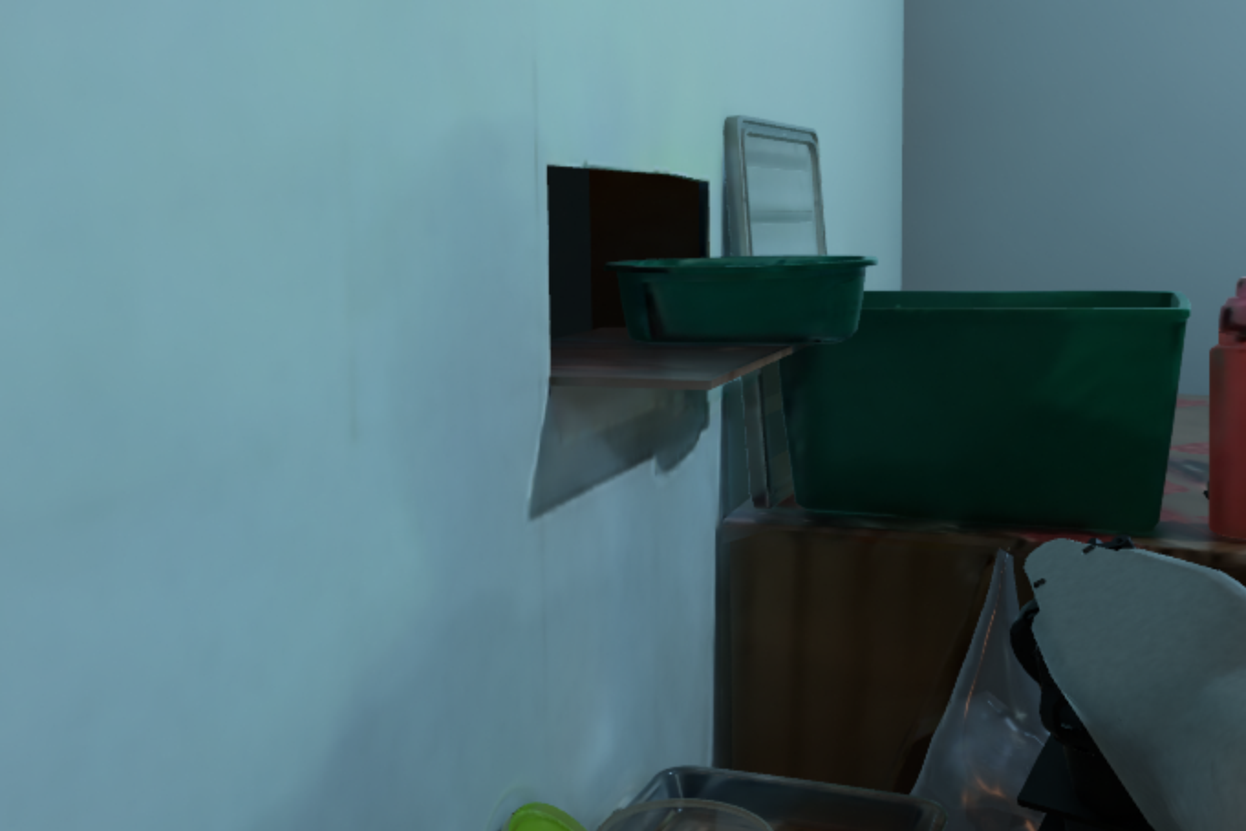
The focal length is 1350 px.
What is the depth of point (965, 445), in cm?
155.4
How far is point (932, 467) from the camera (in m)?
1.57
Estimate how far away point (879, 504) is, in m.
1.60
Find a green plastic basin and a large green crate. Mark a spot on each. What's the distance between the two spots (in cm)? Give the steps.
Green plastic basin: pixel (773, 308), depth ≈ 133.8 cm
Large green crate: pixel (930, 388), depth ≈ 155.3 cm
Gap in the image plane ≈ 21.7 cm
Depth gap = 155.3 − 133.8 = 21.5 cm
Total distance = √(gap in the image plane² + depth gap²) = √(21.7² + 21.5²) = 30.5 cm
